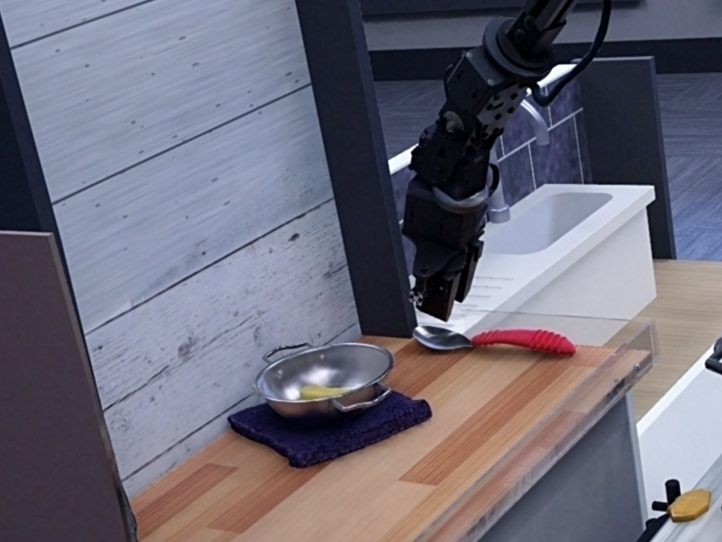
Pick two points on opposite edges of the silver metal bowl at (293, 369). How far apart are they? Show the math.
Actual size: about 9.4 cm
Opposite edges: (253, 381), (385, 384)
Size in the image = sqrt((385 - 253)^2 + (384 - 381)^2) = 132 px
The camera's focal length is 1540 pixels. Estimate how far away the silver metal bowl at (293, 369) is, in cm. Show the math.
Distance = focal length * actual size / size in the image = 1540 * 9.4 / 132 = 109.7 cm
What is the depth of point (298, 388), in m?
1.106
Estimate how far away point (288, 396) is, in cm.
109.7
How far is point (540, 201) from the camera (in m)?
1.501
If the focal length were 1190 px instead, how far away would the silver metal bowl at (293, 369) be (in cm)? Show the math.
Distance = focal length * actual size / size in the image = 1190 * 9.4 / 132 = 84.7 cm
